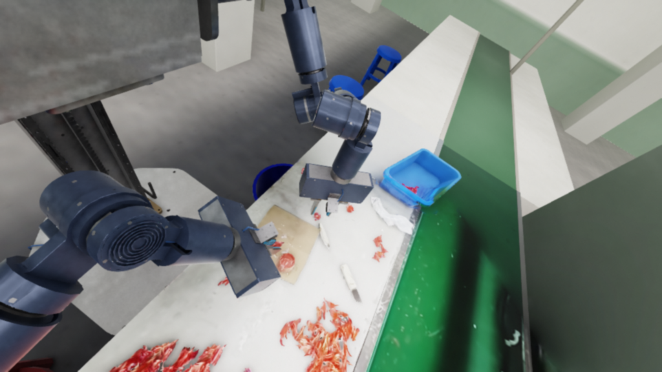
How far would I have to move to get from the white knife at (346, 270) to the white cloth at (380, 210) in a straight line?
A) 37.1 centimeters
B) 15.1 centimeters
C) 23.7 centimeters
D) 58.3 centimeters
C) 23.7 centimeters
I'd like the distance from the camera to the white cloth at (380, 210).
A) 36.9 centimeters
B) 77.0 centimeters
B) 77.0 centimeters
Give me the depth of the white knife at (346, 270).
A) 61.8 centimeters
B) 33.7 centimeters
A) 61.8 centimeters
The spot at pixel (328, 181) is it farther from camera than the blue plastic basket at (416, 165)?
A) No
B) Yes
A) No
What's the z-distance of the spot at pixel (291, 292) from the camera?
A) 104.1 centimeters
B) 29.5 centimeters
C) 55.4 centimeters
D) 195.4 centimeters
C) 55.4 centimeters
